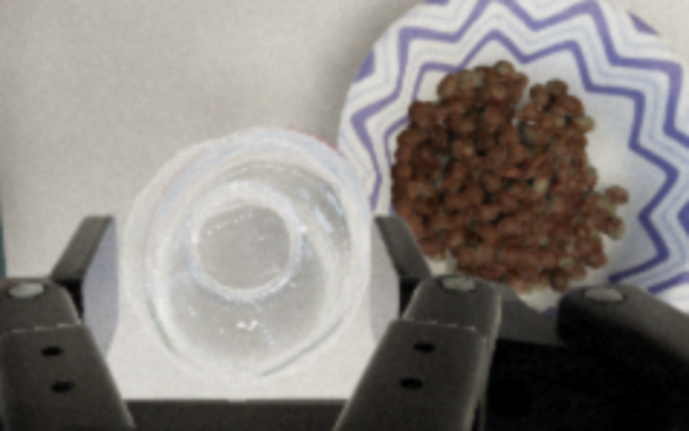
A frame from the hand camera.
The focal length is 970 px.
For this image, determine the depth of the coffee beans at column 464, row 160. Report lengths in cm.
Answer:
Looks like 38.9 cm.
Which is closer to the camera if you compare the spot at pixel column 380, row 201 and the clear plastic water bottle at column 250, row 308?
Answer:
The clear plastic water bottle at column 250, row 308, by the look of it.
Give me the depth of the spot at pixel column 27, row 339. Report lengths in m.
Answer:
The camera is 0.109 m from the spot at pixel column 27, row 339.
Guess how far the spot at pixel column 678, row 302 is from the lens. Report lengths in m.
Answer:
Maybe 0.363 m.
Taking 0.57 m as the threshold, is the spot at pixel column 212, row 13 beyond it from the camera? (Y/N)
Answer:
N
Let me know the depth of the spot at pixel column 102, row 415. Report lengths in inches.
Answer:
3.7 in.
